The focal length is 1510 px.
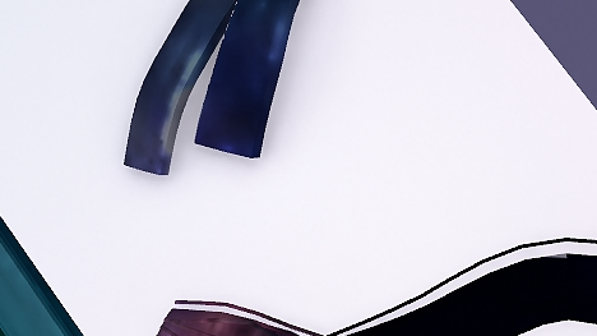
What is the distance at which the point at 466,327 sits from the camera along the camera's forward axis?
2.697ft

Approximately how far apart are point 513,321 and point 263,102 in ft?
0.621

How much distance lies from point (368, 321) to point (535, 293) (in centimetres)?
9.4

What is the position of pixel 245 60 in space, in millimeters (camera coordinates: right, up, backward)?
(-31, 62, -873)

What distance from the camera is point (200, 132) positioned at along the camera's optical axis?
88.1cm

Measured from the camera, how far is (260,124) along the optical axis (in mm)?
870

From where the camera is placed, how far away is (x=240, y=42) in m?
0.877

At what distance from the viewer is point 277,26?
87.4 cm

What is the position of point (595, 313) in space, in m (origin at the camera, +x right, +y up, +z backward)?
(0.161, -0.079, -0.813)

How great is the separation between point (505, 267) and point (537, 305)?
0.029 m

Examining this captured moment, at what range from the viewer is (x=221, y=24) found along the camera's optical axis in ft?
2.922

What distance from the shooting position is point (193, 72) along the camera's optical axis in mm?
879

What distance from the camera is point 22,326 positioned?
0.883 metres

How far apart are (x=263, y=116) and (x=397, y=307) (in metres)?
0.135

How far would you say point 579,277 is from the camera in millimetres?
818

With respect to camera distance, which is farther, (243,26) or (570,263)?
(243,26)

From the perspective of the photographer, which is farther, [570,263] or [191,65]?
[191,65]

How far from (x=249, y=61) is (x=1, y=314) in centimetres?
20.7

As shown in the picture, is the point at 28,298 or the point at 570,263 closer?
the point at 570,263

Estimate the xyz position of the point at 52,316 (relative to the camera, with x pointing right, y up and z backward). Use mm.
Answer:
(-143, -86, -883)

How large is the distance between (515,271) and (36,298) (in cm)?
28.0
